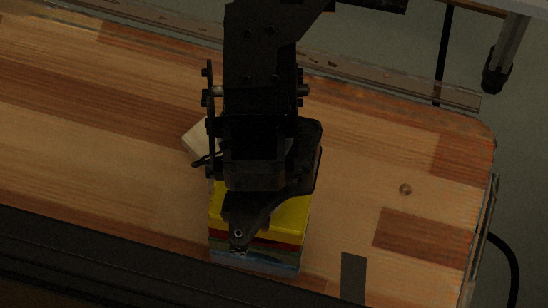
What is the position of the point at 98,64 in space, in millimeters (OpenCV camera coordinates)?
(-123, -63, 1083)

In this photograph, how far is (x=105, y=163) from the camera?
106.2 centimetres

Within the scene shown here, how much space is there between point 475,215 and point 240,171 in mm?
328

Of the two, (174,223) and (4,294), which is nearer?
(4,294)

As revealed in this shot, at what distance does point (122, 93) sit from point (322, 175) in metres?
0.151

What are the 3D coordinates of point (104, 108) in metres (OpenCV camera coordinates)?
(-0.118, -0.031, 1.074)

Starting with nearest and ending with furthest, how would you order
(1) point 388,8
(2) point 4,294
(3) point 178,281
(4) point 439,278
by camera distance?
(3) point 178,281 < (2) point 4,294 < (4) point 439,278 < (1) point 388,8

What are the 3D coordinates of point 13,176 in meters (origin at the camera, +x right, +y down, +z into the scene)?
(-0.178, 0.015, 1.060)

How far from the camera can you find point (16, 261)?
640 millimetres

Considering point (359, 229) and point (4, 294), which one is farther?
point (359, 229)

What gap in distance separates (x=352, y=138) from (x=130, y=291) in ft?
1.490

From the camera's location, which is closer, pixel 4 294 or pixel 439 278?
pixel 4 294

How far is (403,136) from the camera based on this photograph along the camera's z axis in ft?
3.504

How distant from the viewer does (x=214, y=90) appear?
0.744 meters

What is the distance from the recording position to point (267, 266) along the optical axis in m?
1.016

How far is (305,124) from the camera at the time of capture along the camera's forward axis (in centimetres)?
81.2

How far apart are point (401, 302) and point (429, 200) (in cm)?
7.4

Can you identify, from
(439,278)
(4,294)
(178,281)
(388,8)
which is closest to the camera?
(178,281)

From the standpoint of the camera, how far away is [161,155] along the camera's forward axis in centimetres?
106.4

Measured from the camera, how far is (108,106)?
3.525 feet

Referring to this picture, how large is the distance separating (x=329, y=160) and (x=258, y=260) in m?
0.096

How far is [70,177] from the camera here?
1.060m

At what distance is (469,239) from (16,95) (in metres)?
0.328
